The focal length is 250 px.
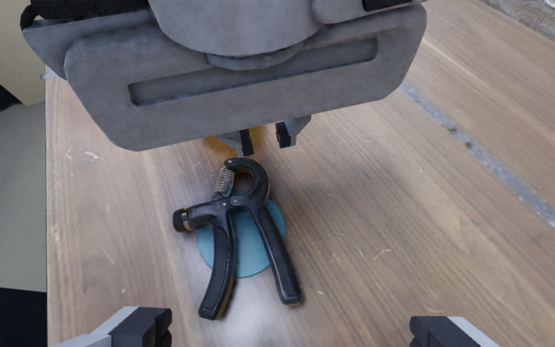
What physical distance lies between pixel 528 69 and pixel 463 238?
305mm

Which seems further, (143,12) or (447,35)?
(447,35)

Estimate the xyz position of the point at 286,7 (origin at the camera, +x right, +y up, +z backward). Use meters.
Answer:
(0.003, 0.060, -0.090)

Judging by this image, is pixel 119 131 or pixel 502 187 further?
pixel 502 187

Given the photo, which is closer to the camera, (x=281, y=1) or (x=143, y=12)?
(x=281, y=1)

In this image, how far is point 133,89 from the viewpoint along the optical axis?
0.435ft

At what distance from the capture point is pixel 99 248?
0.248 metres

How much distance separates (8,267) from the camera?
3.587ft

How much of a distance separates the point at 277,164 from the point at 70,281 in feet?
0.757

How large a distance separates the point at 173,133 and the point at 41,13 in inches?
3.07

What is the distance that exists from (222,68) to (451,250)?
0.257 meters

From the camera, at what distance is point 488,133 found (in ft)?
1.002

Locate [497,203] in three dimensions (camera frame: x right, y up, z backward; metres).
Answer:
(0.229, -0.031, -0.260)

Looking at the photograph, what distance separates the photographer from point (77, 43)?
0.373 feet

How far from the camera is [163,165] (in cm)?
29.6

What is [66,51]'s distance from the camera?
119 millimetres

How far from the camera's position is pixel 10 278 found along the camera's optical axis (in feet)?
3.508

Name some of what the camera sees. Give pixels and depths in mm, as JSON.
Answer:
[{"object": "black hand grip exerciser", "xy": [223, 258], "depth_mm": 217}]
